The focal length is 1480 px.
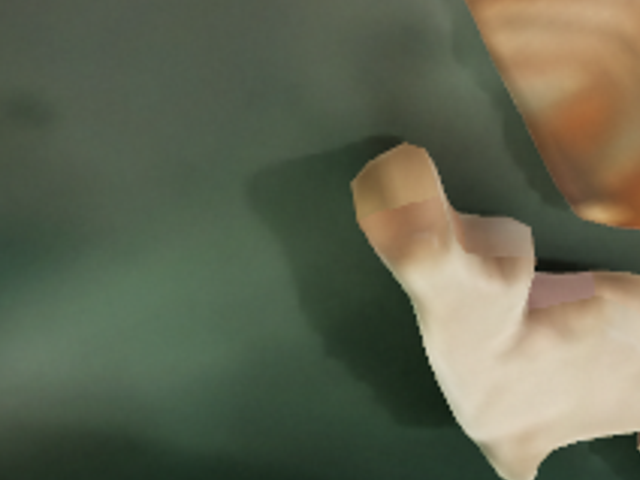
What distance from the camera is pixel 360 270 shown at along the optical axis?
0.583 ft

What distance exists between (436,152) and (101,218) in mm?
40

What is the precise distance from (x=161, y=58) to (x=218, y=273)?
1.22 inches

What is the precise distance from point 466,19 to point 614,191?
0.085ft

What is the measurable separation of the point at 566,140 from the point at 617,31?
0.049 feet

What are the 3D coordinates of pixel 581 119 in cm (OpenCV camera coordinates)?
(2.8, -1.3, 15.6)

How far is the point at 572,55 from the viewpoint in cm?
15.0

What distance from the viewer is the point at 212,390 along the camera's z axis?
0.633ft

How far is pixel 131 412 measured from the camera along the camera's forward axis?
7.74 inches

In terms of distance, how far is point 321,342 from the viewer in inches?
7.33

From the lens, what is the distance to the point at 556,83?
153 millimetres

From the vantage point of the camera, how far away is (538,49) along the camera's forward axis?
149 millimetres

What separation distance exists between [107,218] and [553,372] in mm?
55

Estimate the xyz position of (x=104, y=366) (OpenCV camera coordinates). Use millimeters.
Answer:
(-28, 16, 191)

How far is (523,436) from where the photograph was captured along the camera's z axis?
174 millimetres

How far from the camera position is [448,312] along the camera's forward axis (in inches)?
6.32

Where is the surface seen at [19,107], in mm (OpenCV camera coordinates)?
(-33, -15, 165)
